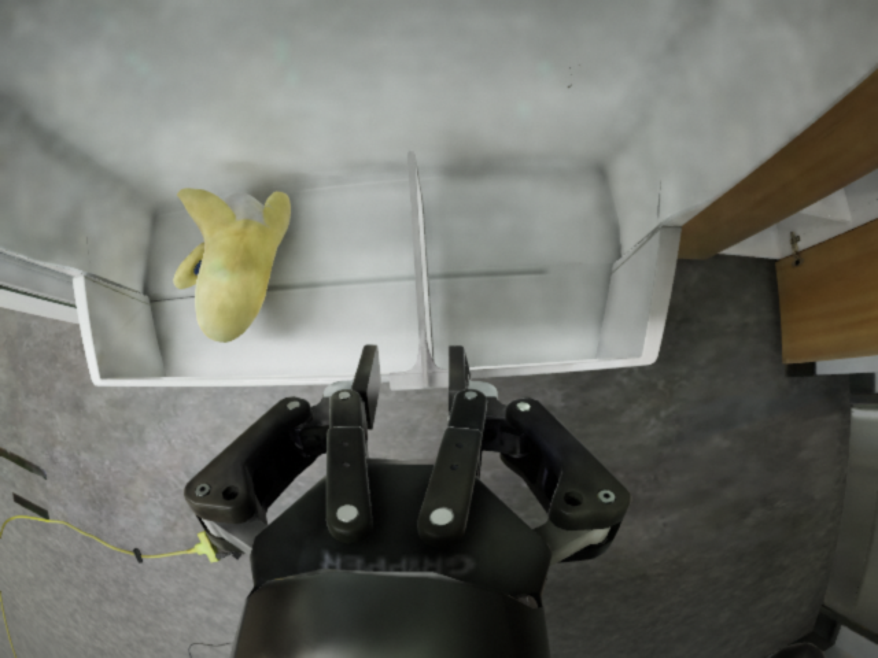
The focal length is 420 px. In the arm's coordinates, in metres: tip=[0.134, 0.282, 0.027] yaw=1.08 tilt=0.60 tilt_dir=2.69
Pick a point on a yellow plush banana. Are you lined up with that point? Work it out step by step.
Yellow plush banana: at (232, 310)
Spot straight below the gripper: (418, 364)
Offset right in the picture ≈ -0.130 m
Offset up in the picture ≈ 0.036 m
Picture right, in the arm's axes = (cos(yaw), sin(yaw)) = (cos(1.08), sin(1.08)) = (0.471, 0.882)
Picture up, in the arm's axes = (-sin(yaw), cos(yaw)) = (-0.882, 0.471)
Move = offset right × picture right + offset up × picture up = -0.130 × (0.471, 0.882) + 0.036 × (-0.882, 0.471) = (-0.093, -0.098) m
Target = tip + move = (0.134, 0.282) + (-0.093, -0.098) = (0.041, 0.184) m
Length of the move = √((-0.093)² + (-0.098)²) = 0.135 m
Lined up (within 0.02 m)? 0.135 ≥ 0.02, so no
